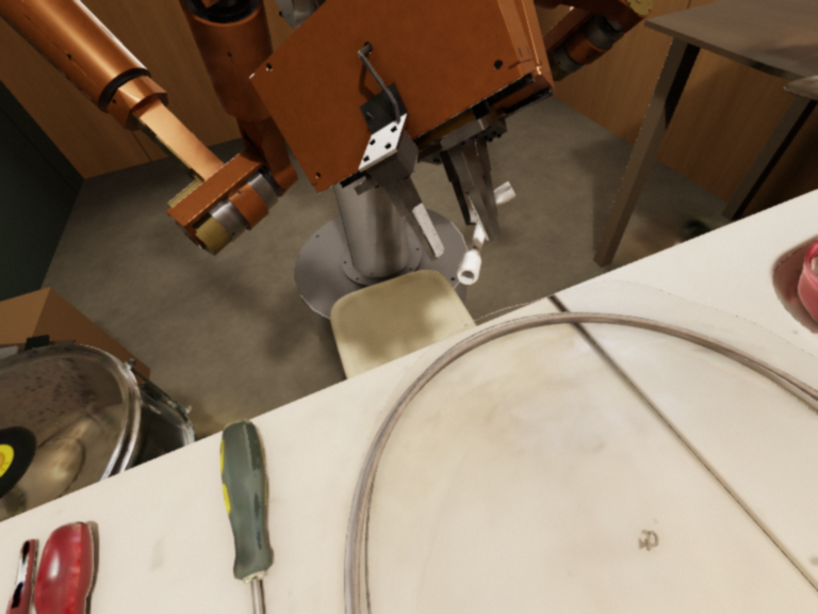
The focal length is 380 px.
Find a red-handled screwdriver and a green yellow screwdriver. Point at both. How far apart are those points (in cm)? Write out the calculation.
Red-handled screwdriver: pixel (69, 556), depth ≈ 27.4 cm
Green yellow screwdriver: pixel (241, 501), depth ≈ 28.4 cm
Offset in the image plane ≈ 12.4 cm
Depth offset = 28.4 − 27.4 = 1.0 cm
Straight-line distance = √(offset in the image plane² + depth offset²) = √(12.4² + 1.0²) = 12.4 cm
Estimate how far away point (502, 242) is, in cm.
168.1
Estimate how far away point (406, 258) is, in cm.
112.1
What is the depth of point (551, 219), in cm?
174.6
